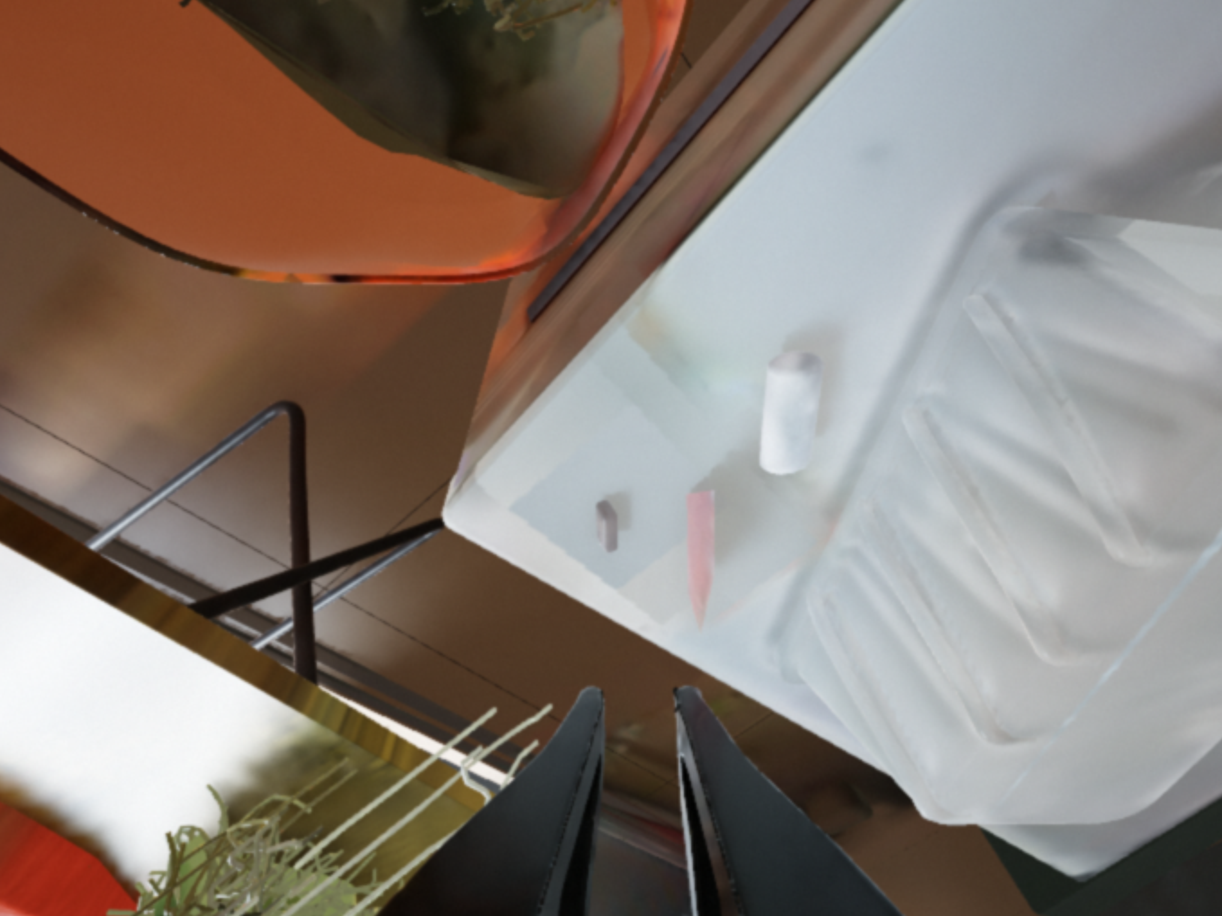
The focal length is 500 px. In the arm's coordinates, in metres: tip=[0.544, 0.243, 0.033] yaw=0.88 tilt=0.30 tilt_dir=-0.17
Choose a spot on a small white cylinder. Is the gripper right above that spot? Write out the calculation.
Small white cylinder: pixel (785, 441)
Where the gripper would land: (611, 519)
Gap right in the picture ≈ 0.064 m
Gap up in the picture ≈ 0.032 m
Picture right, in the arm's axes = (cos(yaw), sin(yaw)) = (cos(0.88), sin(0.88)) = (0.637, 0.771)
Picture up, in the arm's axes = (-sin(yaw), cos(yaw)) = (-0.771, 0.637)
Move = gap right × picture right + gap up × picture up = 0.064 × (0.637, 0.771) + 0.032 × (-0.771, 0.637) = (0.016, 0.070) m
New position = tip + move = (0.544, 0.243) + (0.016, 0.070) = (0.560, 0.313) m
Distance to move = √(0.016² + 0.070²) = 0.072 m
Lined up (within 0.02 m)? 0.072 ≥ 0.02, so no
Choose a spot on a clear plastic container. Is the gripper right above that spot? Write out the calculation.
Clear plastic container: pixel (1051, 648)
Where the gripper would land: (611, 519)
Gap right in the picture ≈ 0.114 m
Gap up in the picture ≈ 0.003 m
Picture right, in the arm's axes = (cos(yaw), sin(yaw)) = (cos(0.88), sin(0.88)) = (0.637, 0.771)
Picture up, in the arm's axes = (-sin(yaw), cos(yaw)) = (-0.771, 0.637)
Move = gap right × picture right + gap up × picture up = 0.114 × (0.637, 0.771) + 0.003 × (-0.771, 0.637) = (0.070, 0.090) m
New position = tip + move = (0.544, 0.243) + (0.070, 0.090) = (0.614, 0.333) m
Distance to move = √(0.070² + 0.090²) = 0.114 m
Lined up (within 0.02 m)? 0.114 ≥ 0.02, so no
